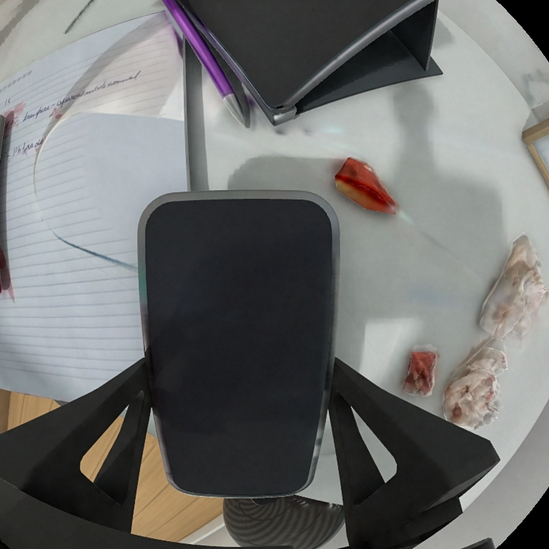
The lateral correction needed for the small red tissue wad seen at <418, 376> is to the right.
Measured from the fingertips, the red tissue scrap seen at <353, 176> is 124 millimeters away.
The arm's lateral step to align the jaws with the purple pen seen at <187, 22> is 34 millimeters to the left.
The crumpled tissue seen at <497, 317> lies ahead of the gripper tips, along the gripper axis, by 32 millimeters.
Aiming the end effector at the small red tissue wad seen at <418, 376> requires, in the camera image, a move down.
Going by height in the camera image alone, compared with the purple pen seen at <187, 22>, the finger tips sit lower.
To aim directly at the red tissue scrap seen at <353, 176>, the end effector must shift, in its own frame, up.
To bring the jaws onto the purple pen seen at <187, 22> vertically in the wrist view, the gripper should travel 183 millimeters up.
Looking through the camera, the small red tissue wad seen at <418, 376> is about 146 millimeters away.
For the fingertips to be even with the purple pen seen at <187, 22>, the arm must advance 90 millimeters.
